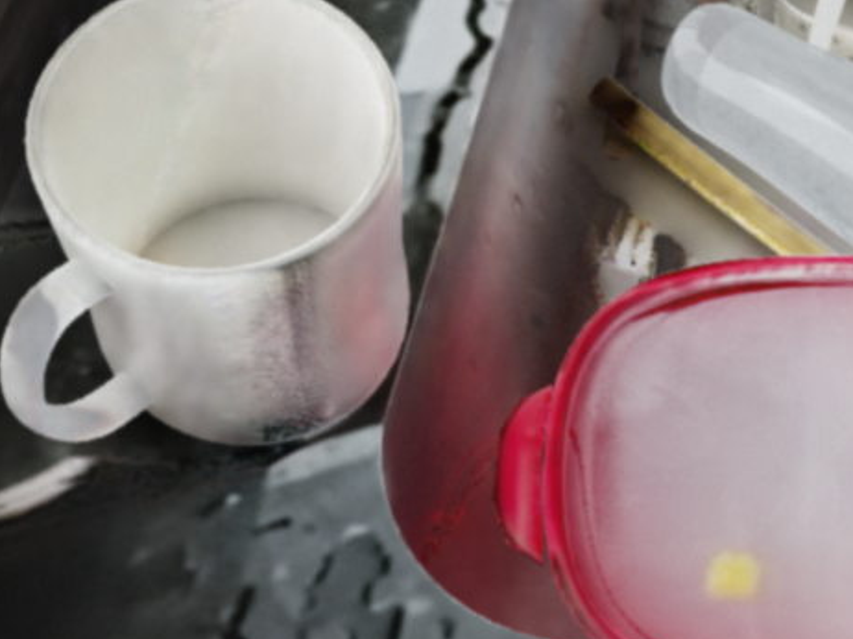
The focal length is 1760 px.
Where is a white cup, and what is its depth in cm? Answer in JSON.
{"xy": [174, 168], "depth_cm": 48.6}
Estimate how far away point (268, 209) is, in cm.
50.9
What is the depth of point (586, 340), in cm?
53.9
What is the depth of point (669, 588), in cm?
51.1
